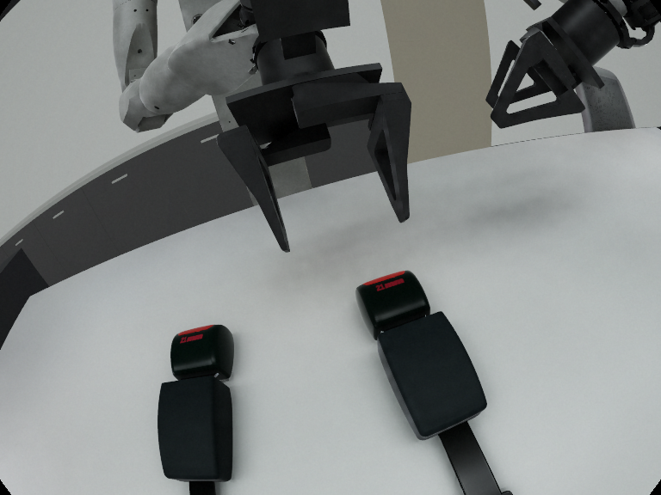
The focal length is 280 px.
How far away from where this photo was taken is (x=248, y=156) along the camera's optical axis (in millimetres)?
147

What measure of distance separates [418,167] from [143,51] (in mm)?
640

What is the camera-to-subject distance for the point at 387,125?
15.3 cm

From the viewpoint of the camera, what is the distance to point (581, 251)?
21.5 cm

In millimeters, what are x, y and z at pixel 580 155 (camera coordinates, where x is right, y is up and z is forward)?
(512, 188, 385)

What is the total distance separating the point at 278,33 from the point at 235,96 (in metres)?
0.063

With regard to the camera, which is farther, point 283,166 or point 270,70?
point 283,166

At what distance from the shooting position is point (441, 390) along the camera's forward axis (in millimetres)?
134

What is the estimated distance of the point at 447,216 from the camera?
12.19 inches

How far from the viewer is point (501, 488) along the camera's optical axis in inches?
3.75

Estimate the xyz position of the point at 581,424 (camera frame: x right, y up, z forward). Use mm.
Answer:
(166, -117, 102)

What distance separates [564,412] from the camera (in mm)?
115

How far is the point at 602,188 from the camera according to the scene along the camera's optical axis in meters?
0.289

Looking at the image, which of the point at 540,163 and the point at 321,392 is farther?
the point at 540,163

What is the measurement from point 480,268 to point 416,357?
13.1 cm

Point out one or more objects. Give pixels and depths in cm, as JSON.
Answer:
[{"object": "black belt extender", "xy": [201, 352], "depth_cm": 18.6}, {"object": "black seat belt buckle", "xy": [441, 368], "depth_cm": 14.3}]

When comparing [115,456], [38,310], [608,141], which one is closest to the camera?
[115,456]

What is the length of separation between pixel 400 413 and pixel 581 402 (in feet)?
0.438
